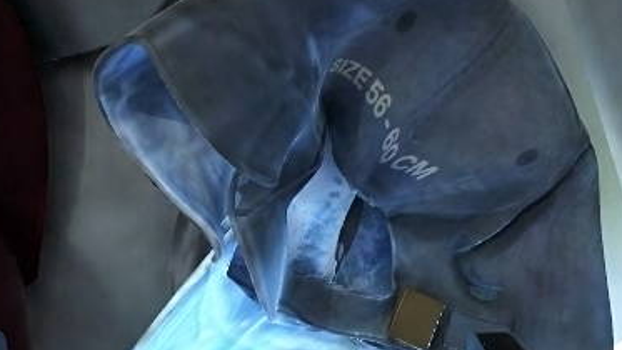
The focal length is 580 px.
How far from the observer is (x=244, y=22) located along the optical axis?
0.133 meters

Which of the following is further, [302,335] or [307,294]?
[302,335]

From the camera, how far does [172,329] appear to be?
168 mm

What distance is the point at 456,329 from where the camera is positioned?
229mm

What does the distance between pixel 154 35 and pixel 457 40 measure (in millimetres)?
111

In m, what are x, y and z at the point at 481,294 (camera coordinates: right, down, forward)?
(0.066, 0.047, 0.235)

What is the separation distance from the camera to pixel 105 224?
218 millimetres

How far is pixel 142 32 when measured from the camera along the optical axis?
0.121 m

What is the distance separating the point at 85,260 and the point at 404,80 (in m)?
0.136

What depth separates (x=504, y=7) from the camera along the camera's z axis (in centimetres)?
20.8

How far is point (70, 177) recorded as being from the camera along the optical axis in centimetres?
21.0

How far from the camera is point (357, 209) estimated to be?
0.752ft

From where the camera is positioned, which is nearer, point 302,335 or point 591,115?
point 302,335

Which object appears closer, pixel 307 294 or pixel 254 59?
pixel 254 59

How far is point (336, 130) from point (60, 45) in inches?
3.77

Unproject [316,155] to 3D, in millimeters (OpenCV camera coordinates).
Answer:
(1, -6, 170)

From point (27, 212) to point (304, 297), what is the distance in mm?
102

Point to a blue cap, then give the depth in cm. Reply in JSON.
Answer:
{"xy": [412, 175], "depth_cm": 21.0}
